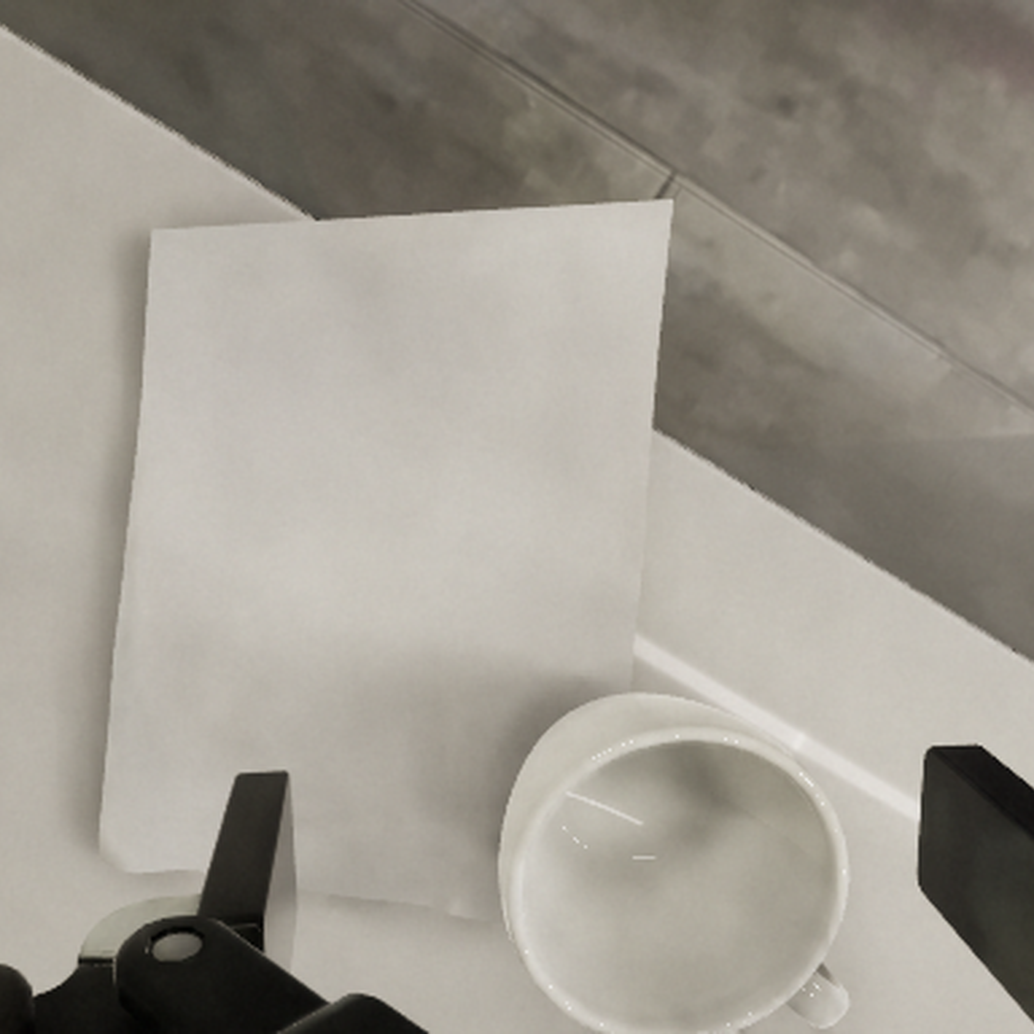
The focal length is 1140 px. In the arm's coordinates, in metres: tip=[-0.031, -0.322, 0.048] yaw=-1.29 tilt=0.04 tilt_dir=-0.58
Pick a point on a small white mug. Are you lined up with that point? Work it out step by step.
Small white mug: pixel (714, 927)
Spot straight below the gripper: (514, 627)
Offset right in the picture: about 0.037 m
Offset up in the picture: about -0.059 m
Picture right, in the arm's axes = (cos(yaw), sin(yaw)) = (cos(-1.29), sin(-1.29)) = (0.277, -0.961)
Picture up, in the arm's axes = (-sin(yaw), cos(yaw)) = (0.961, 0.277)
Move = offset right * picture right + offset up * picture up = 0.037 * (0.277, -0.961) + (-0.059) * (0.961, 0.277) = (-0.046, -0.052) m
New position = tip + move = (-0.031, -0.322) + (-0.046, -0.052) = (-0.077, -0.374) m
Length of the move = sqrt((-0.046)^2 + (-0.052)^2) = 0.069 m
Lined up (within 0.02 m)? 0.069 >= 0.02, so no
